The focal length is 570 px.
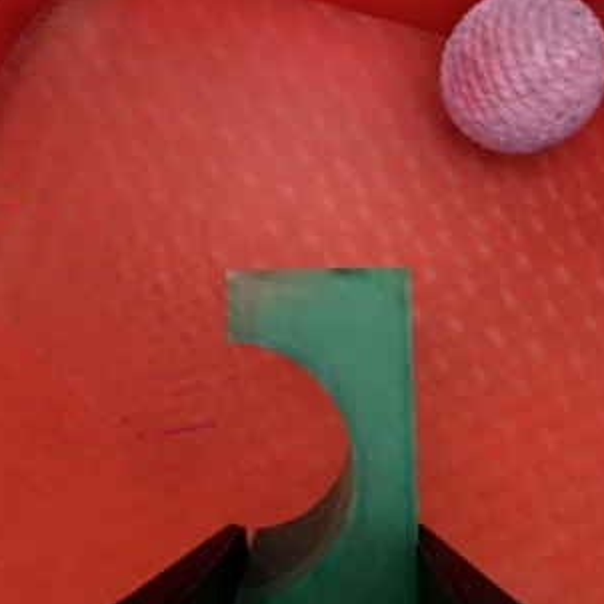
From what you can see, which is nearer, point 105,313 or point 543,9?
point 543,9

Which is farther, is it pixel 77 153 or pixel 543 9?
pixel 77 153

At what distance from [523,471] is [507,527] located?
0.051 ft

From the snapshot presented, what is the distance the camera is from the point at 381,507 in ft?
0.281

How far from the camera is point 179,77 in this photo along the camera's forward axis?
0.163 metres

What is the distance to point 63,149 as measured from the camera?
0.166 meters

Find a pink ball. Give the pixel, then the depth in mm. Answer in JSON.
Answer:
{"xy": [533, 55], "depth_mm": 120}

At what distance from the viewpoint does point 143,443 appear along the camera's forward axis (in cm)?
16.5

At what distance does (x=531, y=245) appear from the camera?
15.7cm

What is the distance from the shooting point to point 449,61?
0.134 meters

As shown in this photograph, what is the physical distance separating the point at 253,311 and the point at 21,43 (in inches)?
5.21

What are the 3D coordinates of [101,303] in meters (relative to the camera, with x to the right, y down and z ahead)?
(-0.056, 0.000, 0.165)

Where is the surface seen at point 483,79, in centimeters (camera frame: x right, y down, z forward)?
(4.2, -5.2, 12.6)

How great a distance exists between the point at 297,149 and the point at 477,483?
0.105 m

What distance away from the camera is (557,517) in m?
0.158

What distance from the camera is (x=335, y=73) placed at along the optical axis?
0.524 ft

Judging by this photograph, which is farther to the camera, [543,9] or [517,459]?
[517,459]

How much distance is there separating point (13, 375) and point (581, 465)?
0.158 meters
